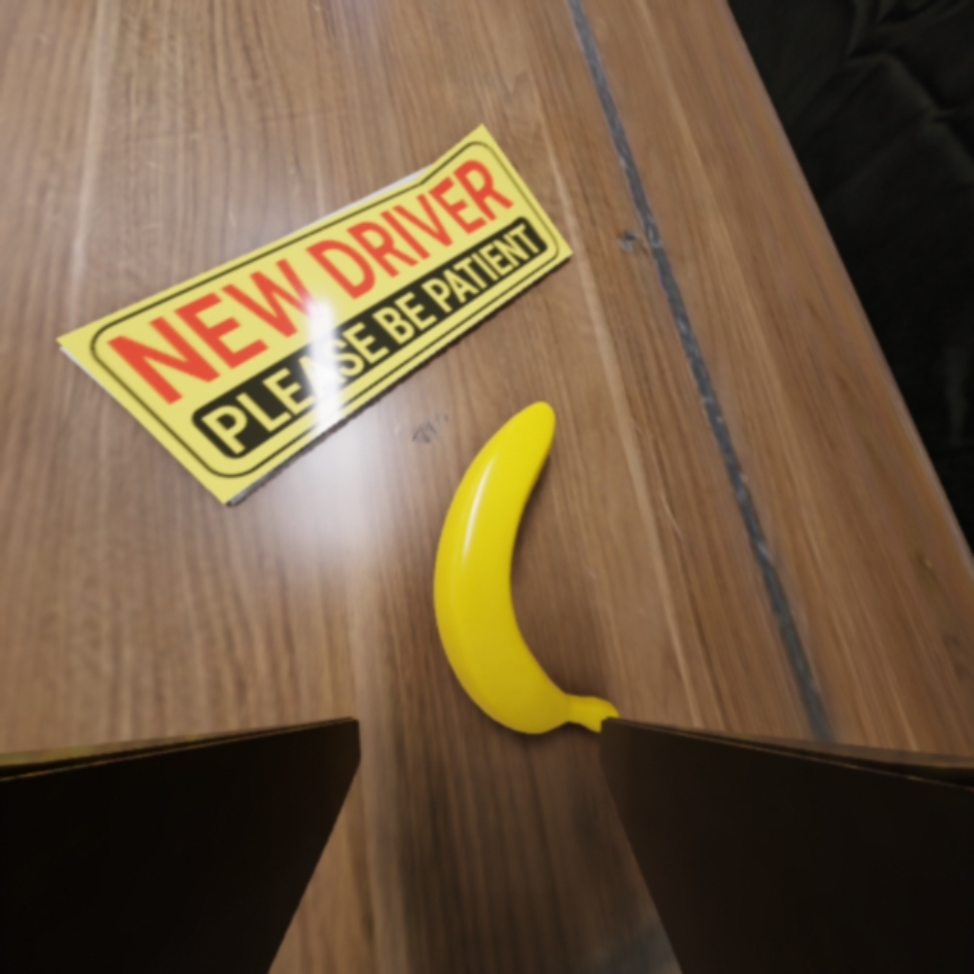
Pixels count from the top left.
In the tool frame, the bumper sticker at <198, 390>'s up/down displacement from the approach line is 9.7 centimeters up.
The lateral move that lines the hand up with the bumper sticker at <198, 390> is 13.2 centimeters left.
To face the yellow banana at <492, 509> head-on, the arm should shift in its camera frame up.
The in-plane displacement between the gripper axis and the spot at <542, 378> amounts to 3.8 centimeters right and 11.5 centimeters up.
The range from the camera to the bumper sticker at <198, 390> is 13.8 centimeters.
The gap from the gripper tips to the spot at <691, 604> is around 17.2 centimeters.
The displacement from the fingertips to the spot at <254, 362> in the end-effector frame is 11.3 centimeters left, 11.2 centimeters up and 8.9 centimeters forward.
